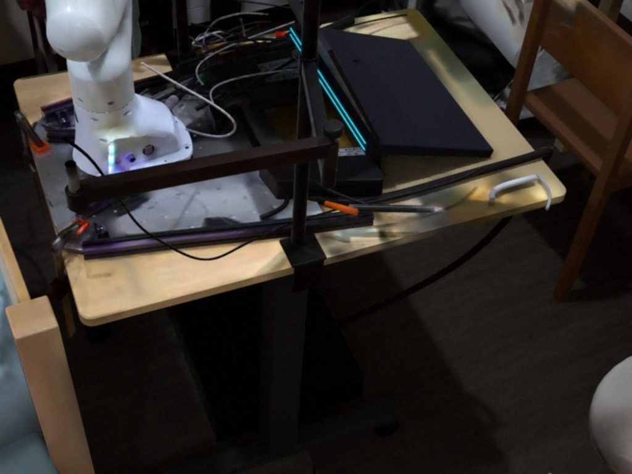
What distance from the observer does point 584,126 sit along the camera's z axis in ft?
8.587

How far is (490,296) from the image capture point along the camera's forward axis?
2773 mm

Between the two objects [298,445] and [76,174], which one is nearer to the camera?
[76,174]

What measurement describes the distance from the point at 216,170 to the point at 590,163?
1.606 m

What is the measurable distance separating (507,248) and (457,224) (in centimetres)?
117.5

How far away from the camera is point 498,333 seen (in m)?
2.677

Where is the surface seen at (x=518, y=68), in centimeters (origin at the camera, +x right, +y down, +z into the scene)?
(56.4, -46.9, 262.1)

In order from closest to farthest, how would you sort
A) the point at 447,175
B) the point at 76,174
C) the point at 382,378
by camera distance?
the point at 76,174 → the point at 447,175 → the point at 382,378

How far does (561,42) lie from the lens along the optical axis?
2475 mm

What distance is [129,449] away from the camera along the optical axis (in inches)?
92.20

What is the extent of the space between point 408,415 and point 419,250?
600 millimetres

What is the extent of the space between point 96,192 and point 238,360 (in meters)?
1.227

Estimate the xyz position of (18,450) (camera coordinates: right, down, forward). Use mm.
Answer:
(-490, 351, 1548)

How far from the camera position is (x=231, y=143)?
6.198 feet

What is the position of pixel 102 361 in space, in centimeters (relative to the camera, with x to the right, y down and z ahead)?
(-57.4, 33.5, 252.0)

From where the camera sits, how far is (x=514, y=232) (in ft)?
9.735

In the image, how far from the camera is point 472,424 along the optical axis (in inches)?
96.82

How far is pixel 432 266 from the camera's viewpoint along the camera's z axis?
2841 mm

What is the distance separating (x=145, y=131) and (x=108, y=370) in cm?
98.8

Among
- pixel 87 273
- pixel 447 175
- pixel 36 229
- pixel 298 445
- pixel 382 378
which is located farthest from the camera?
pixel 36 229

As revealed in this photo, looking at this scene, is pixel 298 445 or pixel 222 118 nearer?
pixel 222 118

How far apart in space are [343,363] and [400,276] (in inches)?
22.03

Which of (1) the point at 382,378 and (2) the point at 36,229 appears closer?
(1) the point at 382,378
